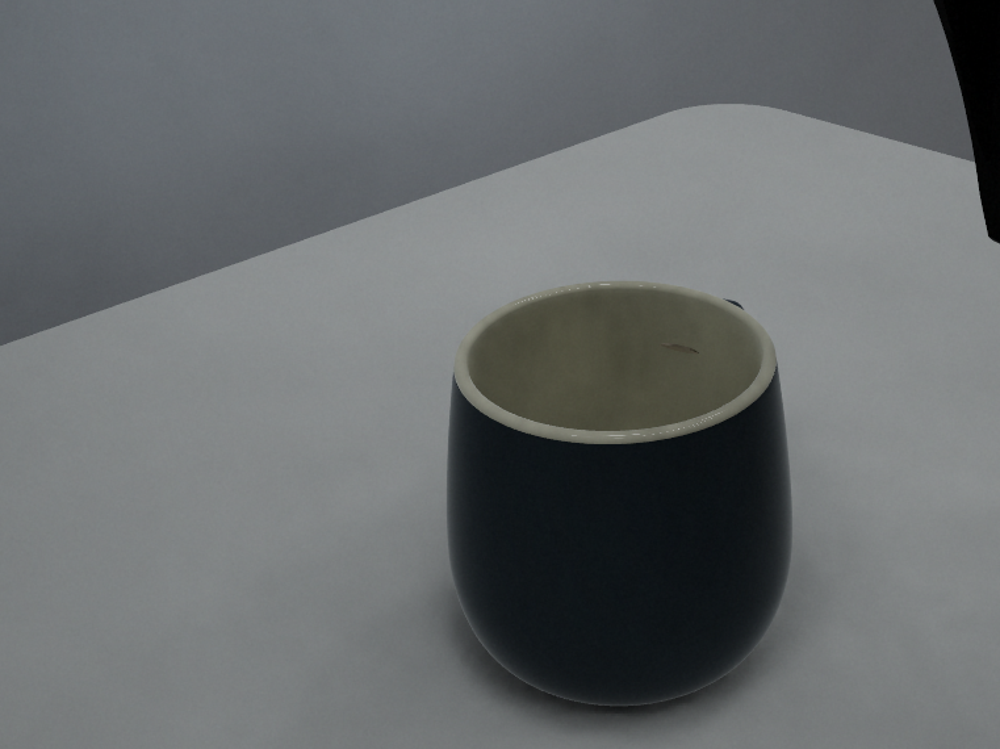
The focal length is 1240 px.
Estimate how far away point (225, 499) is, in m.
0.408
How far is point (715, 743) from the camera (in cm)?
31.3
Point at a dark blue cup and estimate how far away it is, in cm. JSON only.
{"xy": [648, 588], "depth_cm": 29.1}
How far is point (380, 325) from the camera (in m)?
0.512
